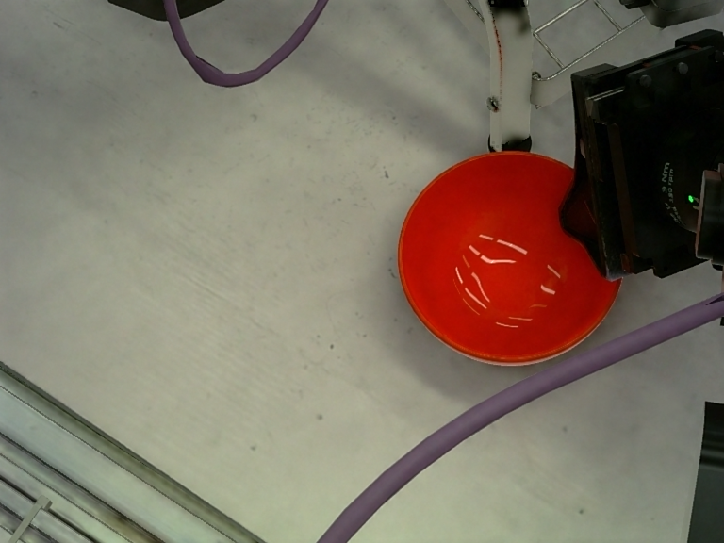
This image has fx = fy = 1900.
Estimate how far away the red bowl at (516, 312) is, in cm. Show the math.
Physical size: about 11.5 cm
Opposite edges: (457, 163), (547, 360)
Apparent size = sqrt((547 - 457)^2 + (360 - 163)^2) = 217 px
Distance = focal length * physical size / apparent size = 1900 * 11.5 / 217 = 100.7 cm
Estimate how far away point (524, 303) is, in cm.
99.4
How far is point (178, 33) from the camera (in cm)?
84.1
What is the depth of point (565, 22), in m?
1.06
